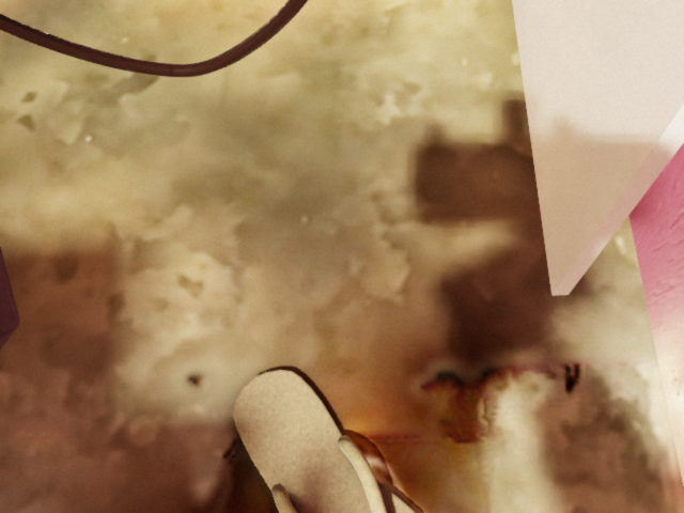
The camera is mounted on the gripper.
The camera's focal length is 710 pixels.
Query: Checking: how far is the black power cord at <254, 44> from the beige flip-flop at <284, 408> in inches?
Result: Straight line: 16.5 inches.
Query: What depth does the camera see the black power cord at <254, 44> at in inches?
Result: Around 10.7 inches.
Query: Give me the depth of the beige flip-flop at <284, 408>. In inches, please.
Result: 24.8 inches or so.
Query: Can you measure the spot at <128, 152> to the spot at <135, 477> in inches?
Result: I'd say 13.2 inches.
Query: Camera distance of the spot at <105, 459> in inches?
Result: 25.1 inches, roughly.
